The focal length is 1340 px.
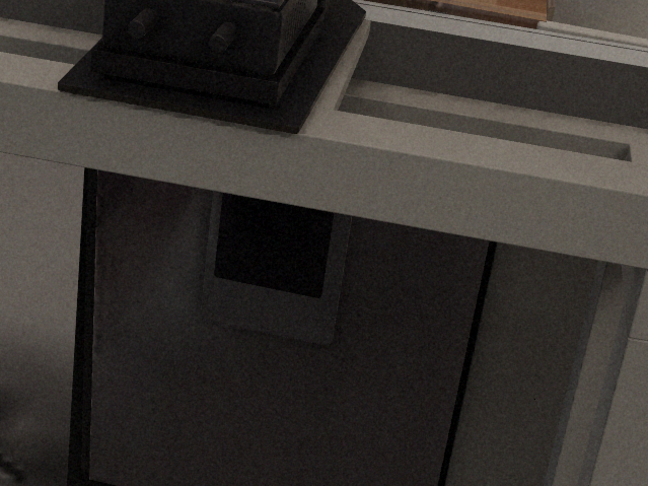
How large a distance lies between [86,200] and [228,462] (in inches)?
10.38

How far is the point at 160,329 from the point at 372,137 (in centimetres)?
50.5

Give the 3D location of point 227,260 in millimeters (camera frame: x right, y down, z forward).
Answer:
(-78, 14, 1087)

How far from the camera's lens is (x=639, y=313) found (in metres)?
0.682

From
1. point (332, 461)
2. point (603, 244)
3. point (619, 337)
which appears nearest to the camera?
point (603, 244)

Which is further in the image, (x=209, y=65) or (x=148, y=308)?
(x=148, y=308)

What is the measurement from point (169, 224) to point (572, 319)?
332 millimetres

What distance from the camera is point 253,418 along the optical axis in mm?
1159

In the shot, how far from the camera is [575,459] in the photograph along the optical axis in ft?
2.927

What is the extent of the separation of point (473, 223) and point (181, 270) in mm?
474

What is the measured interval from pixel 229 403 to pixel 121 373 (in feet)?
0.321

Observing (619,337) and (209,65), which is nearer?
(209,65)

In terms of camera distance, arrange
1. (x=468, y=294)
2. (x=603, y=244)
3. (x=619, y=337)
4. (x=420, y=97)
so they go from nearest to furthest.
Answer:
(x=603, y=244) < (x=619, y=337) < (x=420, y=97) < (x=468, y=294)

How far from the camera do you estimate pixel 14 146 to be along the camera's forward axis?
27.39 inches

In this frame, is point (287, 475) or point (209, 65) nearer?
point (209, 65)

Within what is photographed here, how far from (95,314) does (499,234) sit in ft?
1.799

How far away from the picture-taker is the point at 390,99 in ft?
2.745

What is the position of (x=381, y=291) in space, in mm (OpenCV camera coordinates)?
(46, 39, 1081)

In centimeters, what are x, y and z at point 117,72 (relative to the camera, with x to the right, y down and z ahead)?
(-10.3, -8.5, 67.1)

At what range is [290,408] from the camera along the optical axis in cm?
114.7

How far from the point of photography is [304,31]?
28.84 inches

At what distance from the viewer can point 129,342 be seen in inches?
45.18

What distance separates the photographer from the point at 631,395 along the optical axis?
2.308 feet
